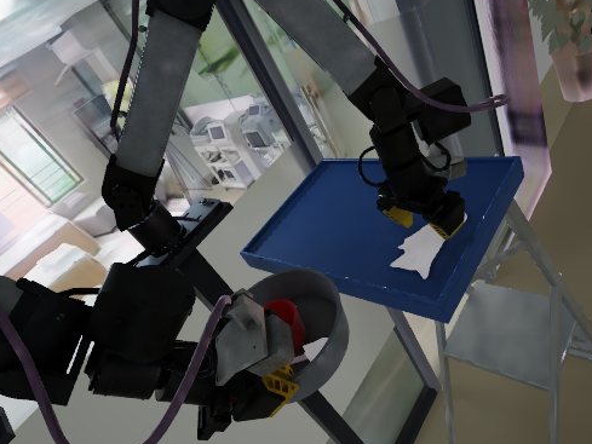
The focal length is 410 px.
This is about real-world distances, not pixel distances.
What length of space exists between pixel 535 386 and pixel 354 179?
0.905 m

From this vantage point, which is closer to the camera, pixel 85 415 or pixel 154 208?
pixel 154 208

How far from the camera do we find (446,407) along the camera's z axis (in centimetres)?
153.8

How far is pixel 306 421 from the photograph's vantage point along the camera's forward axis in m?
1.510

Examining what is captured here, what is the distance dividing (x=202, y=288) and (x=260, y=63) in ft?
2.497

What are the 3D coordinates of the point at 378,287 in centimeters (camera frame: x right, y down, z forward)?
(13.1, 10.4, 64.2)

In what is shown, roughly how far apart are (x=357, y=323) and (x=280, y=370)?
1294 mm

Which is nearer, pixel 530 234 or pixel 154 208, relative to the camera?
pixel 154 208

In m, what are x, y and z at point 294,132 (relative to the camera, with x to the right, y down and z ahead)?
(-0.003, -0.282, 1.304)

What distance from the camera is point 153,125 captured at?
20.07 inches

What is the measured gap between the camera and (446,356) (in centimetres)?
144.9

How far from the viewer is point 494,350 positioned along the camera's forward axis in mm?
1361

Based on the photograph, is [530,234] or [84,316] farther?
[530,234]

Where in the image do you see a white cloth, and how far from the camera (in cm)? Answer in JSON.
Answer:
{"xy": [425, 247], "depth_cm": 66.3}

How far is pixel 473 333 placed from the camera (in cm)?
144.1

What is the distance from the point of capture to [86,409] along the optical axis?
96.4 cm

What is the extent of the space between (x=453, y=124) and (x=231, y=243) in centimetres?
79.5

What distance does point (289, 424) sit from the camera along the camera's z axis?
144.8 cm
